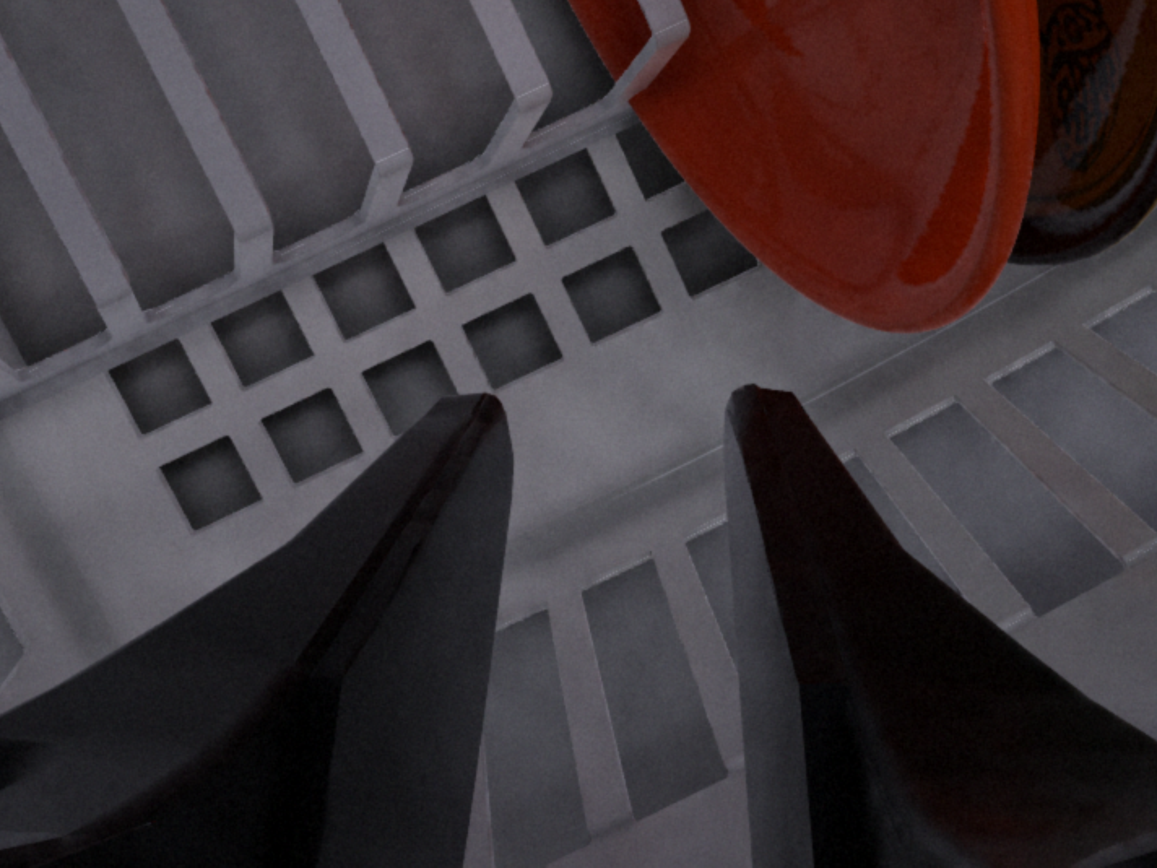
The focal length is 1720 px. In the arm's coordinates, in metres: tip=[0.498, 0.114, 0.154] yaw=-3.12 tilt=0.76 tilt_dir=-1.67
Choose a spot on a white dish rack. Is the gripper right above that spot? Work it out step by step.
White dish rack: pixel (62, 499)
Spot straight below the gripper: (531, 163)
Error right in the picture ≈ -0.084 m
Error up in the picture ≈ -0.060 m
Picture right, in the arm's axes = (cos(yaw), sin(yaw)) = (cos(-3.12), sin(-3.12)) = (-1.000, -0.022)
Picture up, in the arm's axes = (-sin(yaw), cos(yaw)) = (0.022, -1.000)
Move = error right × picture right + error up × picture up = -0.084 × (-1.000, -0.022) + (-0.060) × (0.022, -1.000) = (0.083, 0.062) m
Target = tip + move = (0.498, 0.114) + (0.083, 0.062) = (0.581, 0.176) m
Distance to move = √(0.083² + 0.062²) = 0.104 m
Lined up (within 0.02 m)? 0.104 ≥ 0.02, so no
